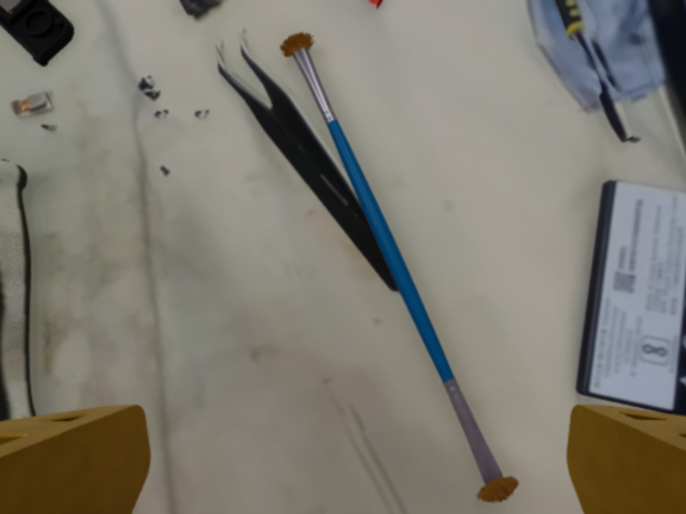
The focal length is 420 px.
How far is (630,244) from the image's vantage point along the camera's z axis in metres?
0.133

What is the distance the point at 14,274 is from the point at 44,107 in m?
0.067

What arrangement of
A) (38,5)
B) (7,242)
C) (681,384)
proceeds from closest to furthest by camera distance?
(681,384), (7,242), (38,5)

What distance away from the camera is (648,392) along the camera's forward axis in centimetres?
12.5

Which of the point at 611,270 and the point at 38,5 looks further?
the point at 38,5

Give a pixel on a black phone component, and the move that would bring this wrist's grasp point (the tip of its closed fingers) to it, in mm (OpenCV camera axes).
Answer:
(37, 35), offset (-123, -121, 95)

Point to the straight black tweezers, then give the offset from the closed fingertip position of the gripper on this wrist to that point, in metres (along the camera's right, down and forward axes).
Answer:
(675, 75), offset (0.114, -0.097, 0.059)

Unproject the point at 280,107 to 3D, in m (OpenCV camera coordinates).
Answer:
(-0.022, -0.056, 0.158)

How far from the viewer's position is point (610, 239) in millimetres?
134

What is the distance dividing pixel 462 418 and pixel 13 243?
0.160m

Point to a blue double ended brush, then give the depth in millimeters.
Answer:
(298, 45), 157 millimeters

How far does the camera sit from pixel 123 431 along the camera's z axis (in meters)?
0.075

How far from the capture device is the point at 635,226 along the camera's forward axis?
0.440 feet

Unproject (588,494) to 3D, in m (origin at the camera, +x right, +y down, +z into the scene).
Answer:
(0.043, 0.042, 0.070)

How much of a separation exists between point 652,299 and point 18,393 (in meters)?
0.208

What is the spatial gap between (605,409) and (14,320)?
6.78 inches

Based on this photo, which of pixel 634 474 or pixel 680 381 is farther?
pixel 680 381

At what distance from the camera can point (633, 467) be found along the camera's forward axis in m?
0.058

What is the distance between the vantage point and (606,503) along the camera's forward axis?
65 mm

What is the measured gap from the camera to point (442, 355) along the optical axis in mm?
132
